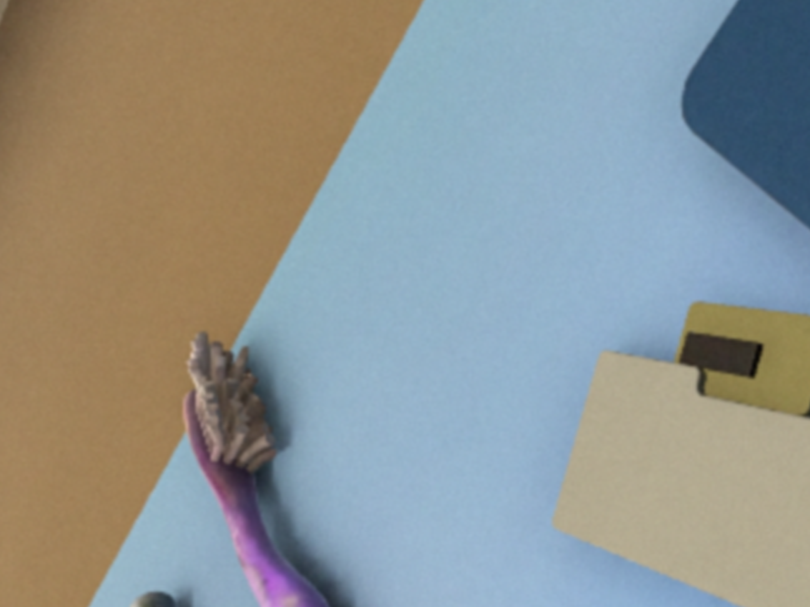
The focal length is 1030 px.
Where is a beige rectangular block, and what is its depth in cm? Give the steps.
Location: (743, 477)
Edges: (689, 586), (767, 309)
Apparent size = sqrt((767 - 689)**2 + (586 - 309)**2) = 288 px
Actual size ~ 3.2 cm
Depth = focal length * actual size / apparent size = 1030 * 3.2 / 288 = 11.4 cm
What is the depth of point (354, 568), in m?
0.172
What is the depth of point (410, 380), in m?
0.173
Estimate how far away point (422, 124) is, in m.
0.191
